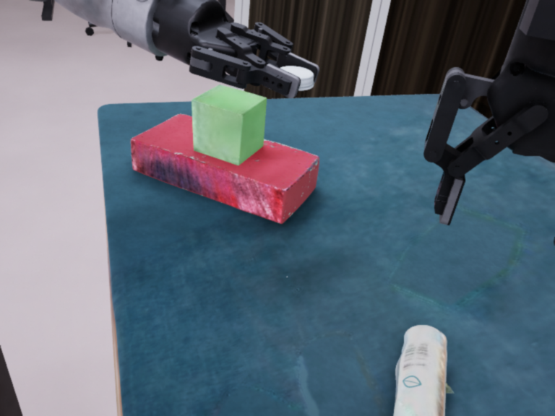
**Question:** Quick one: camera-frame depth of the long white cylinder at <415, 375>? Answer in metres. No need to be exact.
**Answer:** The long white cylinder at <415, 375> sits about 0.40 metres away.

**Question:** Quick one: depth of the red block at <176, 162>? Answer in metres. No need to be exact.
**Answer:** The red block at <176, 162> sits about 0.63 metres away.

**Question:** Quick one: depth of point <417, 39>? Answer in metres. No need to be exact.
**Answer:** Point <417, 39> sits about 1.32 metres away.

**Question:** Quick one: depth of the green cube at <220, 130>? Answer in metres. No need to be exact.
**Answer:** The green cube at <220, 130> sits about 0.60 metres away.

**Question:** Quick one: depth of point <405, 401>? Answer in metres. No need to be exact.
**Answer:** Point <405, 401> sits about 0.38 metres away.

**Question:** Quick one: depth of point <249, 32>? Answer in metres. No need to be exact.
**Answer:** Point <249, 32> sits about 0.53 metres away.

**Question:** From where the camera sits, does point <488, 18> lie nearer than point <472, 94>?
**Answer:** No.

